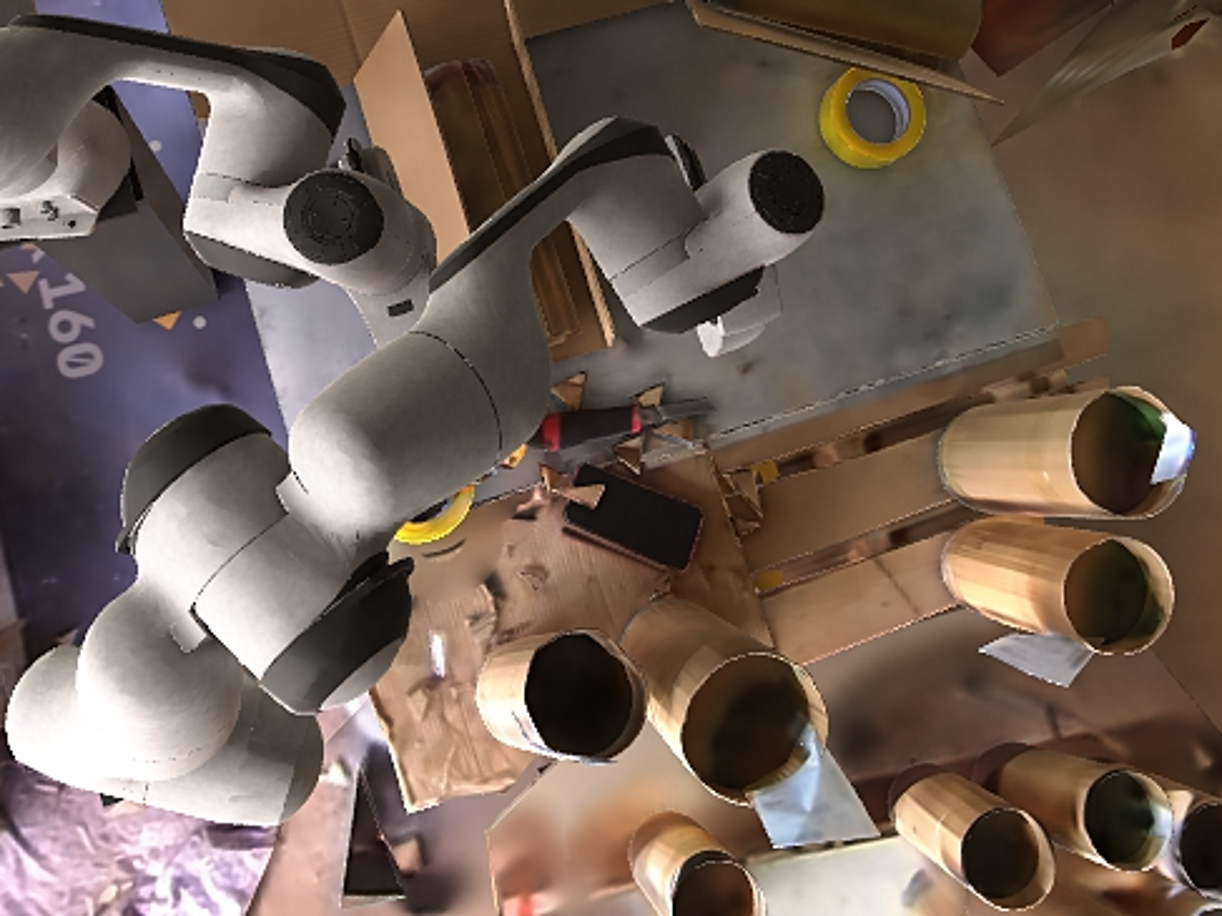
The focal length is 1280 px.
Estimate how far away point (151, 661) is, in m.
0.81
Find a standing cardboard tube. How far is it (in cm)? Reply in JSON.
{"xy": [593, 724], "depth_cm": 119.1}
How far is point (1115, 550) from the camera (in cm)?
130.5
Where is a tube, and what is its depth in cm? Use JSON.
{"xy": [989, 857], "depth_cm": 157.8}
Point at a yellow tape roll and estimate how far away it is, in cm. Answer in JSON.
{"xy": [902, 94], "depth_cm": 160.0}
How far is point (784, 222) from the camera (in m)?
0.99
